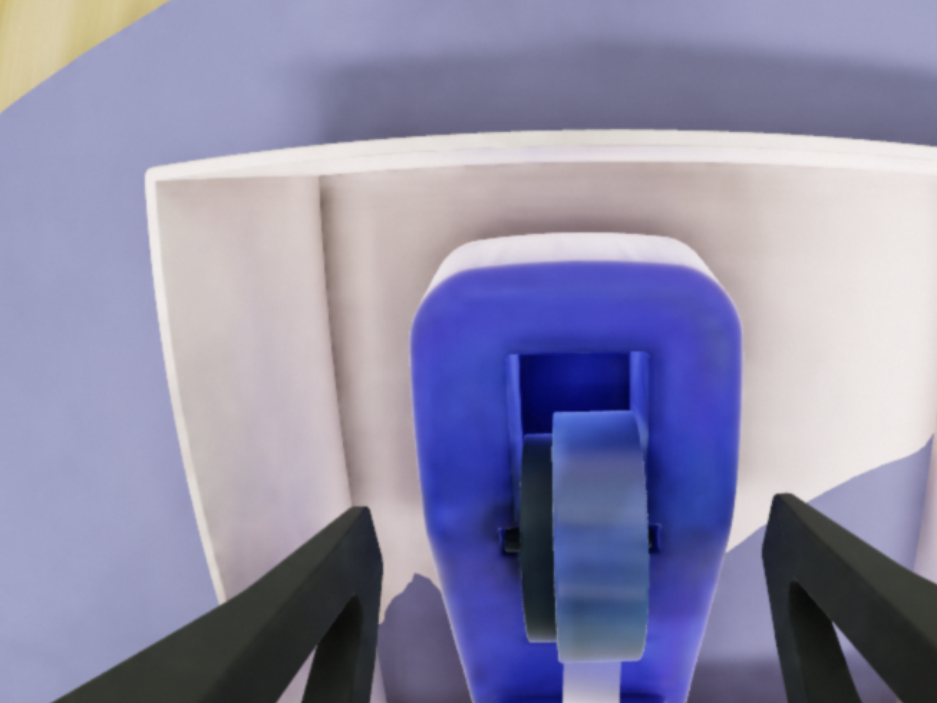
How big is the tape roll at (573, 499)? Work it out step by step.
Actual size ≈ 3.8 cm
Edges: (577, 412), (577, 662)
Size in pixels = 662 - 412 = 250 px
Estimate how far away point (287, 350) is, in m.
0.12
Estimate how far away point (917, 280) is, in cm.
14.7
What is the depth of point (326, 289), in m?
0.15
